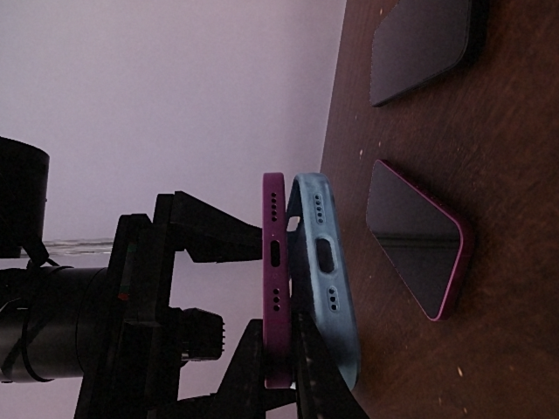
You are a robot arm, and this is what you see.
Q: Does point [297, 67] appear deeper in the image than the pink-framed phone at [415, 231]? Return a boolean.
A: True
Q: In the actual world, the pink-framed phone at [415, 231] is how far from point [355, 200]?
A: I'd say 17.1 centimetres.
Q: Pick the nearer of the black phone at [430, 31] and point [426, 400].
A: Going with the black phone at [430, 31].
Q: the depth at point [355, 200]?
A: 38.6 centimetres, roughly.
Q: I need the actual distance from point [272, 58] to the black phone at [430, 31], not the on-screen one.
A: Straight line: 33.7 centimetres.
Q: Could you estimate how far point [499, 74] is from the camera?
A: 15.2 centimetres, roughly.
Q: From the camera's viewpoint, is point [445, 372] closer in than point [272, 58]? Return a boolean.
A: True
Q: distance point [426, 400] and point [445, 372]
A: My estimate is 4.2 centimetres.
